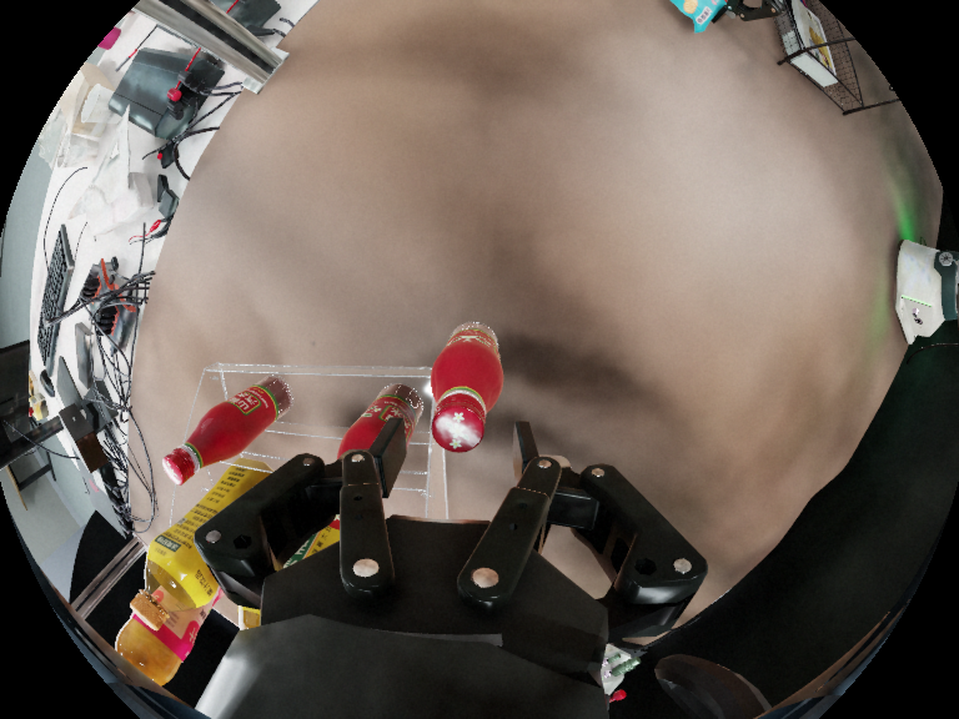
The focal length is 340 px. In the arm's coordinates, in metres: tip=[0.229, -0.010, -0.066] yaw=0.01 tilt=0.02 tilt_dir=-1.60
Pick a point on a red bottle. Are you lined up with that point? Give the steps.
Red bottle: at (227, 428)
Where the gripper would land: (460, 432)
Error right in the image ≈ -0.218 m
Error up in the image ≈ -0.048 m
Image right, in the arm's axes = (cos(yaw), sin(yaw)) = (cos(0.01), sin(0.01)) = (1.000, 0.010)
Image up, in the arm's axes = (-sin(yaw), cos(yaw)) = (-0.010, 1.000)
Move = error right × image right + error up × image up = -0.218 × (1.000, 0.010) + (-0.048) × (-0.010, 1.000) = (-0.218, -0.050) m
Target = tip + move = (0.229, -0.010) + (-0.218, -0.050) = (0.011, -0.060) m
Length of the move = √((-0.218)² + (-0.050)²) = 0.224 m
Lined up (within 0.02 m)? 0.224 ≥ 0.02, so no
